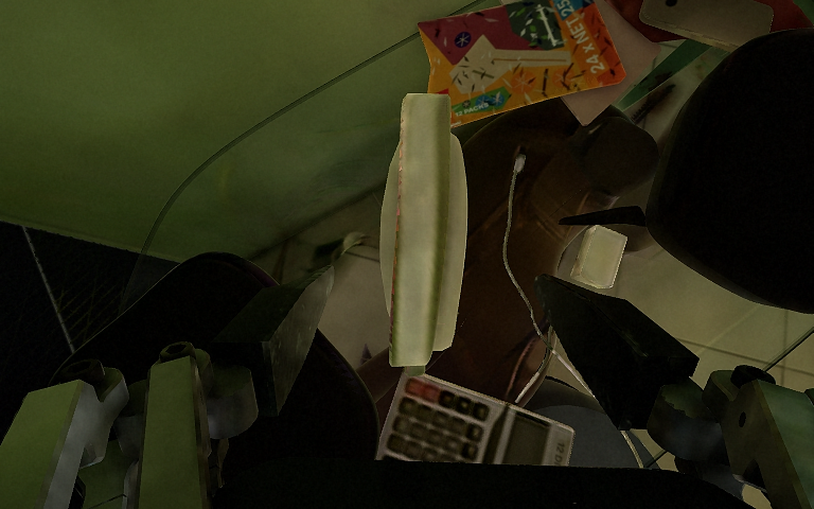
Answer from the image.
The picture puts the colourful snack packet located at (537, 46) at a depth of 41 centimeters.
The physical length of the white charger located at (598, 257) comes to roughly 6 centimeters.
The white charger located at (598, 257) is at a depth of 35 centimeters.
